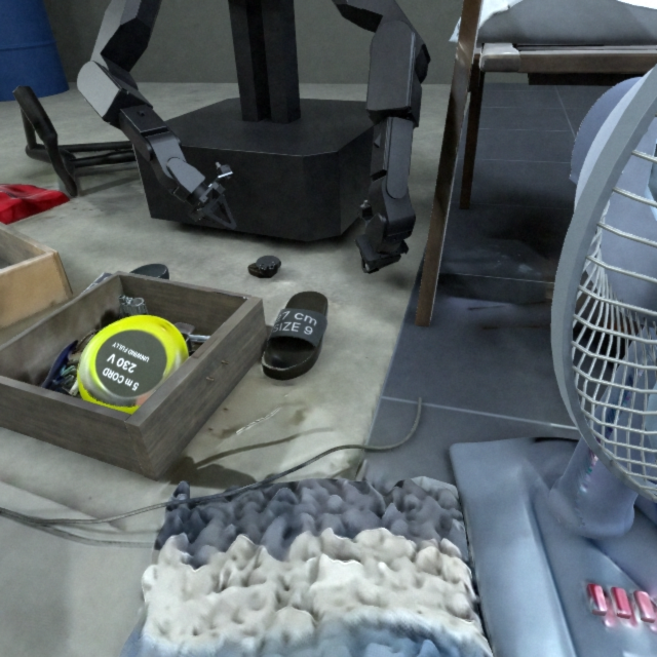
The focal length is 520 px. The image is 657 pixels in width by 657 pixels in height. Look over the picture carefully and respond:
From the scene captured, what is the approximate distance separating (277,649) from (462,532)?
9.40 inches

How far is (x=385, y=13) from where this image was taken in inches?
38.38

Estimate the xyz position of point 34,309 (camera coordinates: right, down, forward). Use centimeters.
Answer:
(-63.4, -4.1, 111.3)

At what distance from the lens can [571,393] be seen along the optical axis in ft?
0.877

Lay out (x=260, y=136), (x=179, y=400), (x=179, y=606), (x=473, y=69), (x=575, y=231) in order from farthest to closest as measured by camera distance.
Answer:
(x=260, y=136) > (x=473, y=69) > (x=179, y=400) > (x=179, y=606) > (x=575, y=231)

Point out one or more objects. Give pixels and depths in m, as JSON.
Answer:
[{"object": "red cloth", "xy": [22, 205], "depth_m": 1.567}, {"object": "wooden tool box", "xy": [41, 408], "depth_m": 0.742}, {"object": "black slipper", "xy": [288, 360], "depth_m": 0.914}, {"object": "wooden furniture", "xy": [579, 65], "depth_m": 0.744}, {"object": "grey cable", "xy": [92, 520], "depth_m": 0.650}]

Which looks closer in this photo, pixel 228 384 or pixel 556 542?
pixel 556 542

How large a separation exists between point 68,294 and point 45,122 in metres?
0.759

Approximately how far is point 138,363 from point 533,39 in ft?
2.889

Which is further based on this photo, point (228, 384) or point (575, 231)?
point (228, 384)

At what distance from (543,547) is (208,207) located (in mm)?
928

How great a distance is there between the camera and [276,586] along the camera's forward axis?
0.561 m

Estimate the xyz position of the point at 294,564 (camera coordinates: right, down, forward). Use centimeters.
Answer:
(-3.9, 26.4, 57.9)

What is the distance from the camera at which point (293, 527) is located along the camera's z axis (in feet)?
2.058

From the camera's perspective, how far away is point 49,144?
5.282 ft

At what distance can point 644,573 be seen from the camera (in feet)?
1.752

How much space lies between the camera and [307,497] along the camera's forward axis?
2.135 feet

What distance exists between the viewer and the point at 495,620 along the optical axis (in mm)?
529
